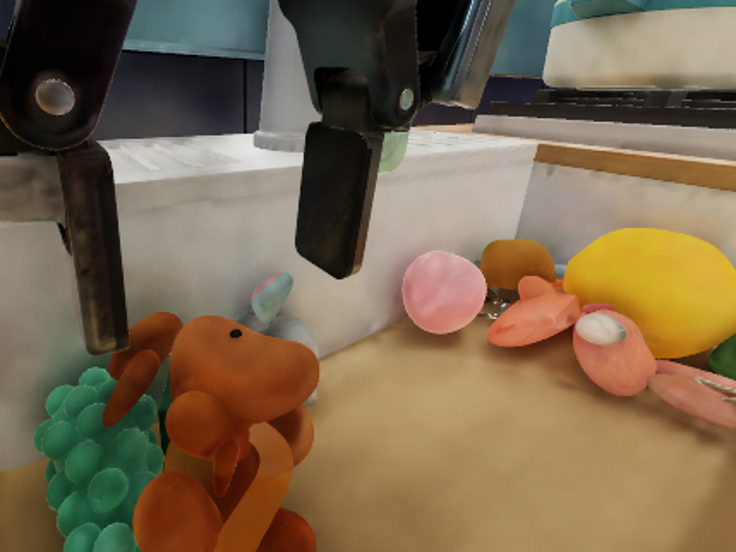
Between the salmon pink plush toy at <604, 333> and the orange plush toy at <230, 434>, which is nearer the lens? Answer in a sentence. It looks like the orange plush toy is nearer.
How far from the camera would you say the yellow ball at <635, 268> is? [cm] Round it. Answer in a sentence. Its depth is about 21 cm.
How much further from the lens than the surface at <62, 282> is the white pot at <702, 48>? [cm] Round it. Tell me briefly. Roughly 16 cm farther from the camera.
The pink ball shaped toy at <440, 304> closer than 30 cm to the lens? Return a boolean. true
How much more distant from the viewpoint is the surface at <633, 76> than the surface at <112, 510>? [cm] Round it. Answer in a sentence. It's 18 cm farther away.
depth of the surface at <709, 170>
[cm] Round it. Tell me briefly. Somewhere near 24 cm.
